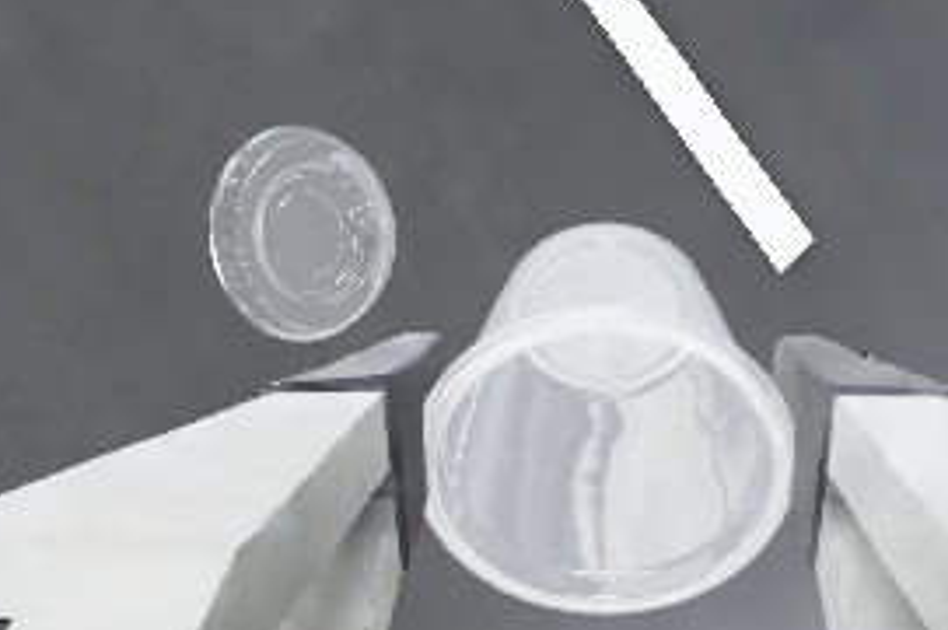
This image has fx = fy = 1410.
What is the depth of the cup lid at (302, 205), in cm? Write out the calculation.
Actual size ≈ 4.7 cm
Endpoints: (302, 126), (302, 338)
Size in pixels = 338 − 126 = 212 px
Distance from the camera = focal length × actual size / size in pixels = 1410 × 4.7 / 212 = 31.3 cm
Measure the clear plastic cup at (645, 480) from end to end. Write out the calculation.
Actual size ≈ 4.2 cm
Endpoints: (486, 322), (738, 573)
Size in pixels = √((738 − 486)² + (573 − 322)²) = 356 px
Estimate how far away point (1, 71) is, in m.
0.349
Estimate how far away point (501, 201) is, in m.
0.298
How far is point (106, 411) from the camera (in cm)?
35.2
